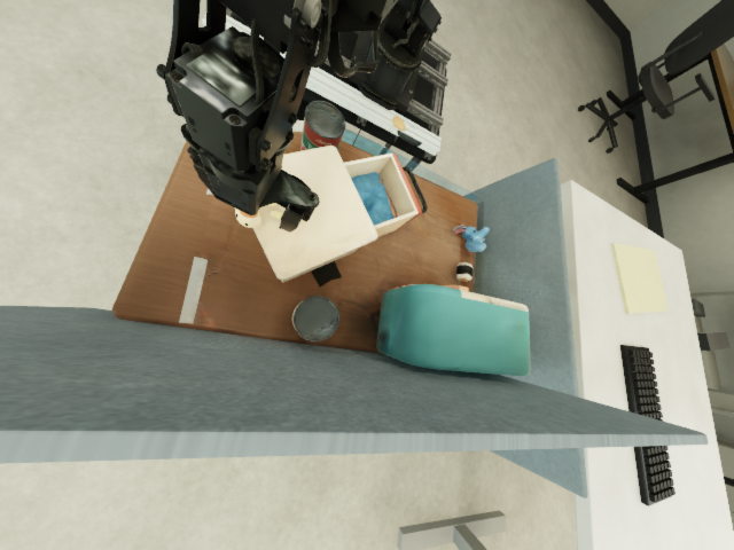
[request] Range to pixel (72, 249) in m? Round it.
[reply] 0.74 metres
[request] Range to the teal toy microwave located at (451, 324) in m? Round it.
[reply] 0.28 metres
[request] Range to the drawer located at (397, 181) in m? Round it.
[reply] 0.38 metres
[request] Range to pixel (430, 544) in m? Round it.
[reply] 1.00 metres
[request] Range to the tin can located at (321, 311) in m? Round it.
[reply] 0.32 metres
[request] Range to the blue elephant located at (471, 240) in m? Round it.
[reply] 0.49 metres
